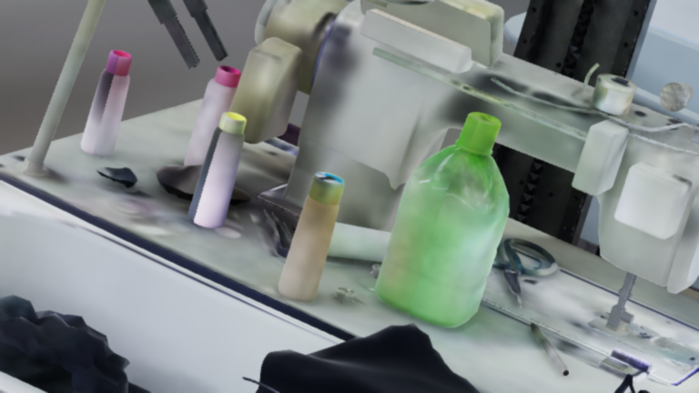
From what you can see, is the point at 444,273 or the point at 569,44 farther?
the point at 569,44

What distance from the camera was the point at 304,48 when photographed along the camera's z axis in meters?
2.814

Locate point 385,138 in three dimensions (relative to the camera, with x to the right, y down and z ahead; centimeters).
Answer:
(3.7, -6.0, 278.6)

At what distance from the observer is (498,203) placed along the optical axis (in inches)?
102.18

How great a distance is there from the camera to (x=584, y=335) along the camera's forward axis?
8.904ft

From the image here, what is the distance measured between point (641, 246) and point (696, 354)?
0.462 feet

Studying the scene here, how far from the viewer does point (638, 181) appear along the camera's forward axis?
8.673ft

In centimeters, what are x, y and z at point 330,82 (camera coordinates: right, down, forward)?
(-1.9, -11.9, 280.4)

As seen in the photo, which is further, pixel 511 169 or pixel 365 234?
pixel 511 169

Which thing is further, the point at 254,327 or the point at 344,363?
the point at 254,327

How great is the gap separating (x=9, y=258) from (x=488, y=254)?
0.465 metres

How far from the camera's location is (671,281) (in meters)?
2.690

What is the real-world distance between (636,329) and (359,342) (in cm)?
44.0

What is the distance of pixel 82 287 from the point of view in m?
2.618

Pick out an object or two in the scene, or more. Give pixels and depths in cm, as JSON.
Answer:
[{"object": "tan thread spool", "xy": [297, 283], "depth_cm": 257.9}, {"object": "pale pink cylinder", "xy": [117, 81], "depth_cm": 279.1}, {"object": "short off-white cylinder", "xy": [604, 95], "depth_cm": 267.2}, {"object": "green plastic bottle", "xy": [421, 279], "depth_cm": 261.5}, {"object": "yellow-topped cylinder", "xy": [220, 147], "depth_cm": 268.2}, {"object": "thread stand", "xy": [56, 107], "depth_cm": 268.8}]

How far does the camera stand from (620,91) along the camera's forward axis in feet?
8.750

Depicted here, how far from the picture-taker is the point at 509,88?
2714mm

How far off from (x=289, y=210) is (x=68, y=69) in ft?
0.972
